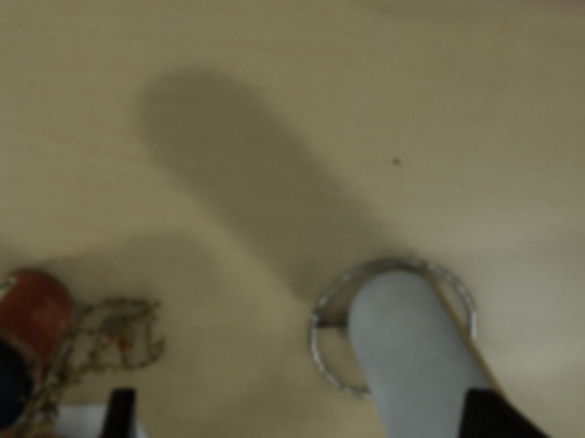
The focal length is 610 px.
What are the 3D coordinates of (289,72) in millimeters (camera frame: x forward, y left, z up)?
(456, 8, 98)

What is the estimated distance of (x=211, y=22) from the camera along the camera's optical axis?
1.452 ft

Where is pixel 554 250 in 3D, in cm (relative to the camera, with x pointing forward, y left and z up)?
(51.0, -19.2, -3.0)

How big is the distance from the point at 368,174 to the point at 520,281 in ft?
0.497

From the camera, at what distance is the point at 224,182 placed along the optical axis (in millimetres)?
476

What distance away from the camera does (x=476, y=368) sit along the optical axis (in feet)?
1.227

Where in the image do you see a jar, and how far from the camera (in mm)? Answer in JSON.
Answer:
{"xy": [51, 308], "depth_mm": 450}

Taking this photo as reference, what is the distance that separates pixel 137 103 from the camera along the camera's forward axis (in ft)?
1.490

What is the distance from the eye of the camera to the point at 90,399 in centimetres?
52.8

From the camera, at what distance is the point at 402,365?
15.17 inches

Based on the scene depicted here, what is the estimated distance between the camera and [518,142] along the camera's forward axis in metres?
0.483

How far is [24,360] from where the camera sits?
0.386 m
